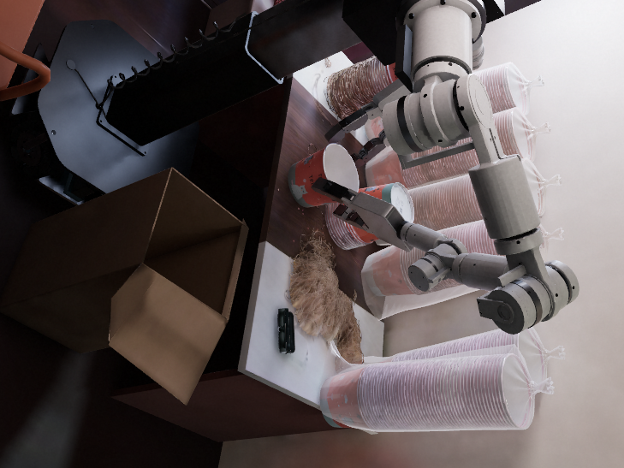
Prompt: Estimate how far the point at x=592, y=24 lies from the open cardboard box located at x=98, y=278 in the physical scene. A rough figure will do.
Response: approx. 1.8 m

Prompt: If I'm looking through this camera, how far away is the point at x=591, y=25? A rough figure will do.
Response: approx. 2.4 m

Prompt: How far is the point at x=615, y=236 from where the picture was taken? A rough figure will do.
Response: approx. 2.0 m

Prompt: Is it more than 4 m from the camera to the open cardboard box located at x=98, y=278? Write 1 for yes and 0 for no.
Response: 0

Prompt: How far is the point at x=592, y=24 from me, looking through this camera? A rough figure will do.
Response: approx. 2.4 m

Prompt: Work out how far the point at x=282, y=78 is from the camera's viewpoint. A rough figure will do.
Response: approx. 1.8 m

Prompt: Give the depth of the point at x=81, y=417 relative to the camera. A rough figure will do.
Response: approx. 2.1 m

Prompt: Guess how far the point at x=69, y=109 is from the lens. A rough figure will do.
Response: approx. 1.9 m

